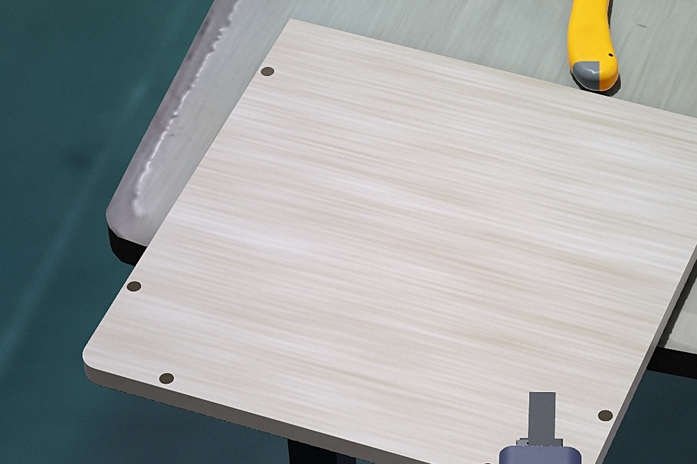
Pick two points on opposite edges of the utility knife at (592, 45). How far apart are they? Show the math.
True size ≈ 3.2 cm
Edge pixels: (567, 45), (612, 45)
Apparent size = 612 − 567 = 45 px
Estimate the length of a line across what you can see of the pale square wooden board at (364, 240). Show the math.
True size ≈ 35.0 cm
Edge pixels: (183, 189), (665, 326)
Apparent size = √((665 − 183)² + (326 − 189)²) = 501 px
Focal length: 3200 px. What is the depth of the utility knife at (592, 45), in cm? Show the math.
Depth = focal length × true size ÷ apparent size = 3200 × 3.2 ÷ 45 = 227.6 cm
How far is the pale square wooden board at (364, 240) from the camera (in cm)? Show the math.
Depth = focal length × true size ÷ apparent size = 3200 × 35.0 ÷ 501 = 223.6 cm
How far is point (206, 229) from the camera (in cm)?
217.3
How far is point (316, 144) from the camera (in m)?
2.227
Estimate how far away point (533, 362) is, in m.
2.083
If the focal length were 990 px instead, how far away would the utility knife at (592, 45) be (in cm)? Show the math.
Depth = focal length × true size ÷ apparent size = 990 × 3.2 ÷ 45 = 70.4 cm
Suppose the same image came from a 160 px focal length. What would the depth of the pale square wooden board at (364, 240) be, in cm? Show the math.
Depth = focal length × true size ÷ apparent size = 160 × 35.0 ÷ 501 = 11.2 cm
